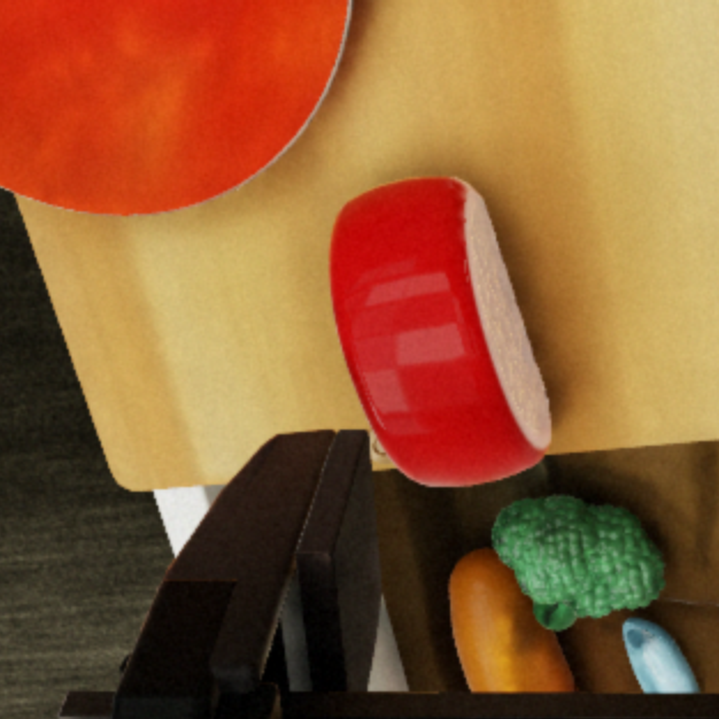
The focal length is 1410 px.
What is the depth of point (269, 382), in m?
0.276
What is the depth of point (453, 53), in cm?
24.2
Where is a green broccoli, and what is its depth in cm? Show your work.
Position in the image: (586, 545)
Edge pixels: (514, 572), (647, 534)
Size in the image = √((647 − 514)² + (572 − 534)²) = 138 px
Physical size ≈ 3.9 cm
Depth = focal length × physical size / size in the image = 1410 × 3.9 / 138 = 39.8 cm
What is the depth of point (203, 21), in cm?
24.3
